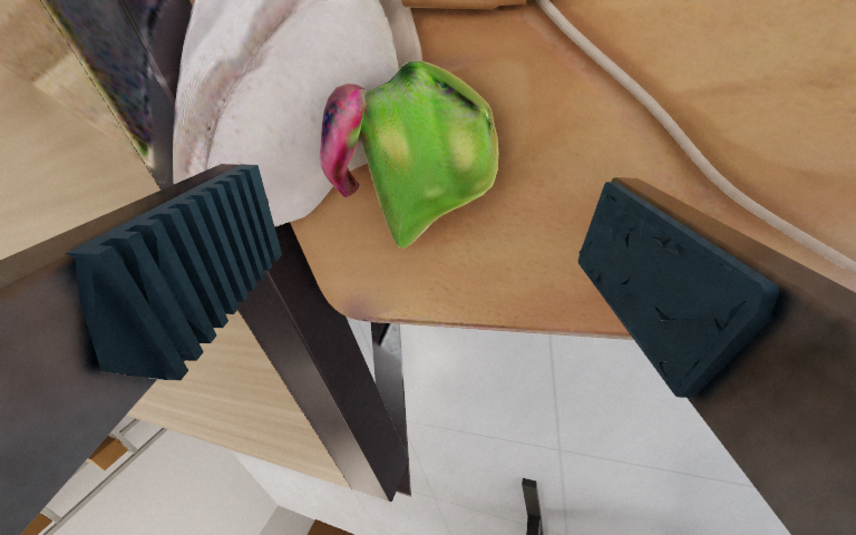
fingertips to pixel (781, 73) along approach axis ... 4.1 centimeters
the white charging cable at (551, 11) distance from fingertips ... 8.6 centimeters
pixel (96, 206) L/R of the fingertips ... Left
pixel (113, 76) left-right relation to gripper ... Left
